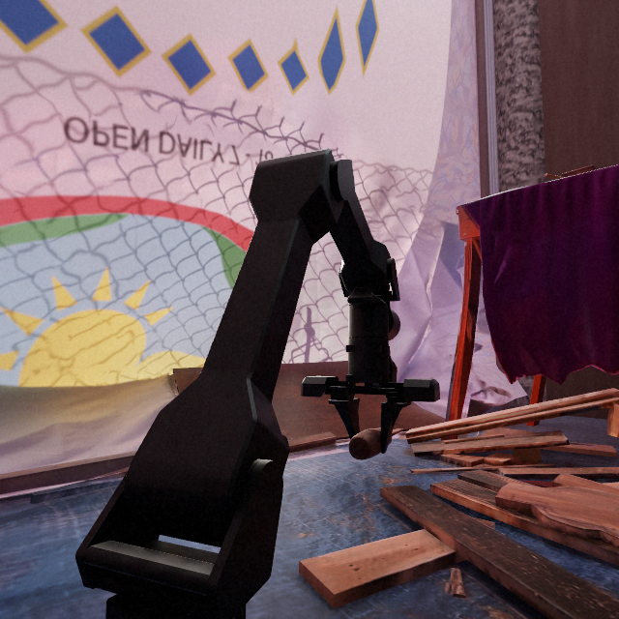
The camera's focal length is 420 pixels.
Q: Looking at this photo, would you say the chisel located at (x=367, y=448) is nearer to the camera than the wooden slat located at (x=608, y=451)? Return a boolean.
A: True
Q: Let me know the depth of the dark weathered slat located at (x=542, y=588). Use a full sentence.
A: Relative to the camera, the dark weathered slat located at (x=542, y=588) sits at a depth of 12.0 inches.
Q: How far is the point at (x=208, y=593) from me, looking through this camera? Tell me briefly.
A: The depth of the point at (x=208, y=593) is 7.1 inches.
Q: Which one's nearer, the point at (x=253, y=523) or the point at (x=291, y=282)? Use a full sentence.
A: Looking at the point at (x=253, y=523) and the point at (x=291, y=282), the camera sits closer to the point at (x=253, y=523).
Q: If you measured straight from the dark weathered slat located at (x=542, y=588) to the wooden slat located at (x=608, y=451) with a ruler, what would you get? Use a full sentence.
A: As the crow flies, the dark weathered slat located at (x=542, y=588) to the wooden slat located at (x=608, y=451) is 24.1 inches.
Q: camera to the point at (x=181, y=405) distance pls
Tell me briefly.
A: The camera depth at the point at (x=181, y=405) is 10.0 inches.
Q: What is the Euclidean distance between the chisel located at (x=367, y=448) and the point at (x=156, y=485)? Use a full sentence.
A: The real-world distance between the chisel located at (x=367, y=448) and the point at (x=156, y=485) is approximately 14.1 inches.
Q: The point at (x=156, y=485) is how far from the camera? Use a full sentence.
A: The image puts the point at (x=156, y=485) at a depth of 8.7 inches.
